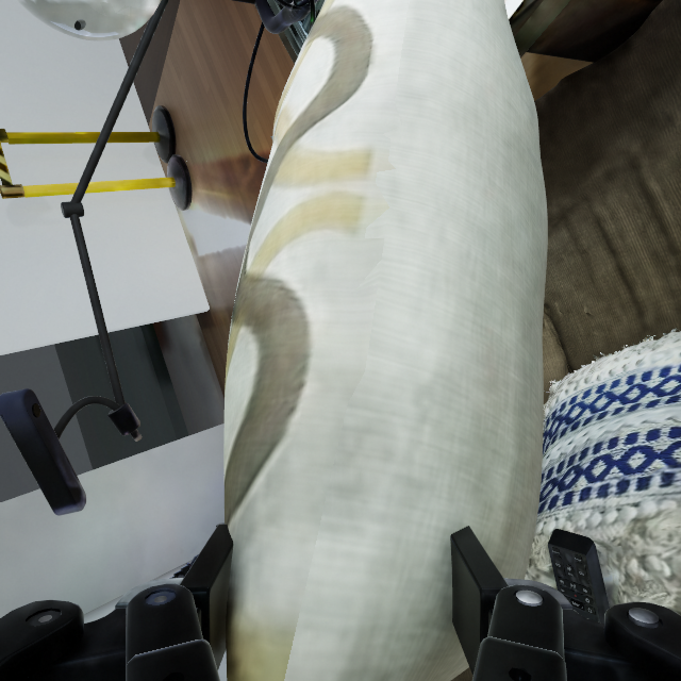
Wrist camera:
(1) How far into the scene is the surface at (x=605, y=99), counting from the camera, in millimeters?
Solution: 679 millimetres
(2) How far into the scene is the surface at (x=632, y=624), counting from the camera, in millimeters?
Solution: 86 millimetres
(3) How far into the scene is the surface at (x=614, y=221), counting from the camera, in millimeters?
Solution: 712 millimetres
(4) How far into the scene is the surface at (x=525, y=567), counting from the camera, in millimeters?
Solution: 170 millimetres
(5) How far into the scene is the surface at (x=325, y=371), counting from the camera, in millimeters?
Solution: 145 millimetres
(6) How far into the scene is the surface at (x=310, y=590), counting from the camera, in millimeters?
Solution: 107 millimetres
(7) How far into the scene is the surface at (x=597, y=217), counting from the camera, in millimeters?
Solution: 728 millimetres
